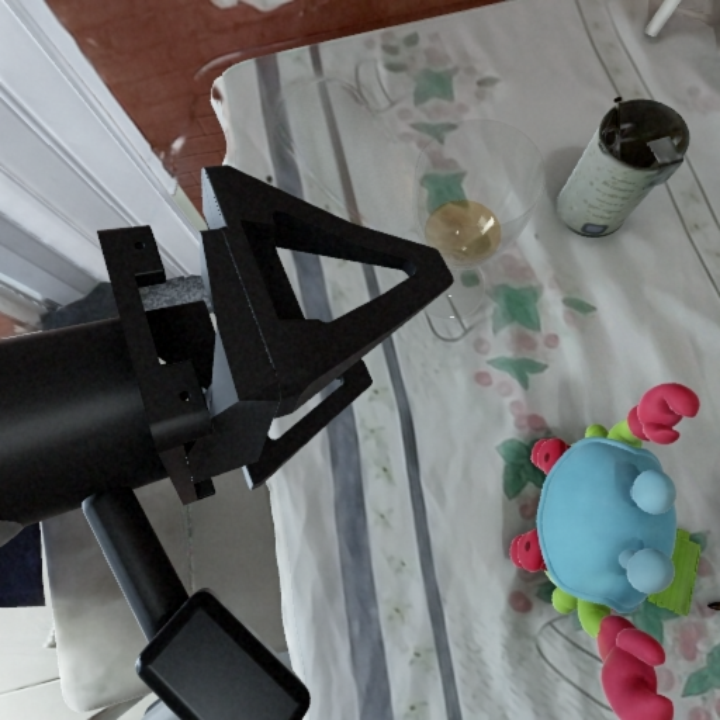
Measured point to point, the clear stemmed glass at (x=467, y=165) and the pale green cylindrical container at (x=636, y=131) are 189 mm apart.
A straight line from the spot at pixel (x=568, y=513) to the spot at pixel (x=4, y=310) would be 1380 mm long.
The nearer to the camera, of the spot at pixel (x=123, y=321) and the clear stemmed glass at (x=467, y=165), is the spot at pixel (x=123, y=321).
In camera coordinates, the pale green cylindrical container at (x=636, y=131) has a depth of 401 mm.
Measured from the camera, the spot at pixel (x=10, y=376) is 118 mm away.
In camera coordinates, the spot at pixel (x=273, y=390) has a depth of 97 mm.
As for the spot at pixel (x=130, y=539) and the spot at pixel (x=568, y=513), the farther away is the spot at pixel (x=568, y=513).
